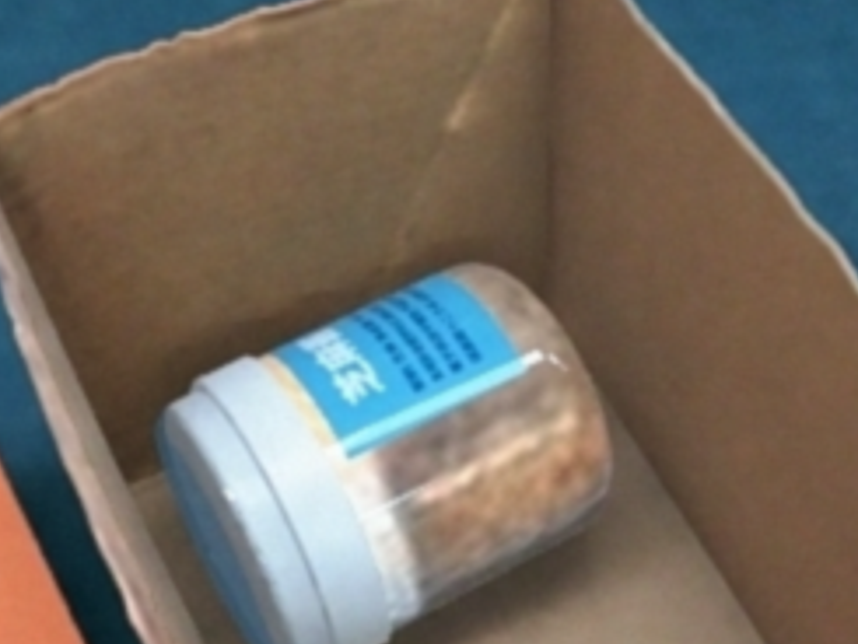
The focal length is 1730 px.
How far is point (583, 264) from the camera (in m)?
0.441
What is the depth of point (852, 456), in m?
0.343
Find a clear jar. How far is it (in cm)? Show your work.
Location: (478, 365)
Endpoints: (388, 297), (521, 563)
Size in the image = sqrt((521 - 388)**2 + (563 - 297)**2) = 297 px
True size ~ 6.9 cm
Distance from the camera = focal length * true size / size in the image = 1730 * 6.9 / 297 = 40.2 cm
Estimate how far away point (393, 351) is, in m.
0.390
